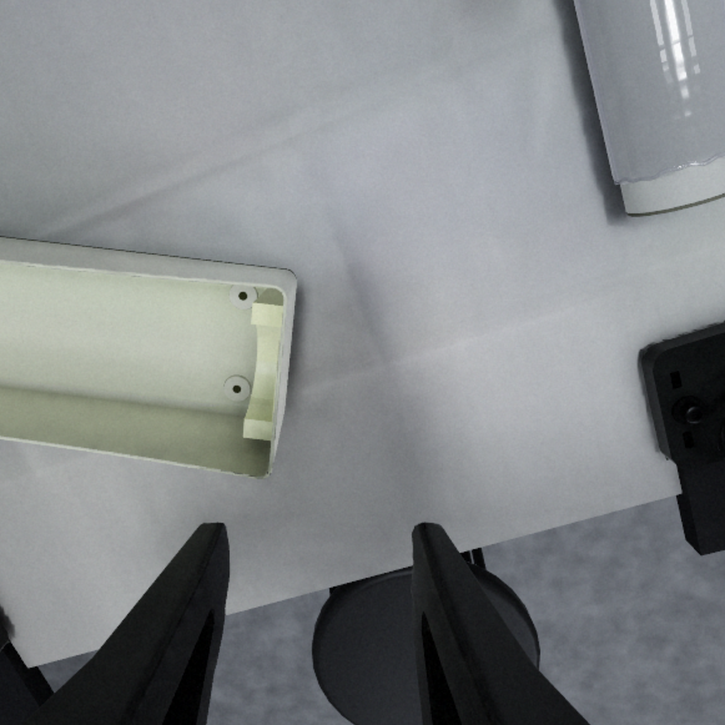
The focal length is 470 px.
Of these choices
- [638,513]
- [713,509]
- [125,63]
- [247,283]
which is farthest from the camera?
[638,513]

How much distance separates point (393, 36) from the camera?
21.2 centimetres

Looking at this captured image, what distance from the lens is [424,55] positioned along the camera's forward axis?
21.5 centimetres

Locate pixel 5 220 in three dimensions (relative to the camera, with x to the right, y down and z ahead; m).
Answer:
(-0.190, -0.076, 0.231)

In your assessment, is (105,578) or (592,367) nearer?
(592,367)

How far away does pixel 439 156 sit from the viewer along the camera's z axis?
230mm

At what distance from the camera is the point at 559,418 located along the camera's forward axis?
276mm

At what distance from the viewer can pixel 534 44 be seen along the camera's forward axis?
21.6cm

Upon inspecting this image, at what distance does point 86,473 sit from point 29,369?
72 millimetres

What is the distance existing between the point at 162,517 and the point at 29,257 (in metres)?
0.18

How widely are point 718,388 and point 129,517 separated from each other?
33.7 centimetres

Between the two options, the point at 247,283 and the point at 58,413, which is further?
the point at 58,413

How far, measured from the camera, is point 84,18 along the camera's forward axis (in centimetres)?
20.3

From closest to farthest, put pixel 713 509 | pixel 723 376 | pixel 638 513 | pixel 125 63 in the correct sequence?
pixel 125 63 < pixel 723 376 < pixel 713 509 < pixel 638 513

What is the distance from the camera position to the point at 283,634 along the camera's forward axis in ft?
4.20

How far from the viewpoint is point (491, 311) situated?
0.26 metres

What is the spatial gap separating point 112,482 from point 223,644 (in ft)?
4.04

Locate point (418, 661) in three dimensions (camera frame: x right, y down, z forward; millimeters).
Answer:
(10, 54, 92)

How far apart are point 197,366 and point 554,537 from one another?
116.5 centimetres

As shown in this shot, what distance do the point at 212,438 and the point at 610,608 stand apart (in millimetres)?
1364

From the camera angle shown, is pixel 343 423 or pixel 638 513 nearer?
pixel 343 423

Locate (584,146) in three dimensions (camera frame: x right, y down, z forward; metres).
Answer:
(0.106, -0.105, 0.231)

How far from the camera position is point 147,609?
0.228 feet
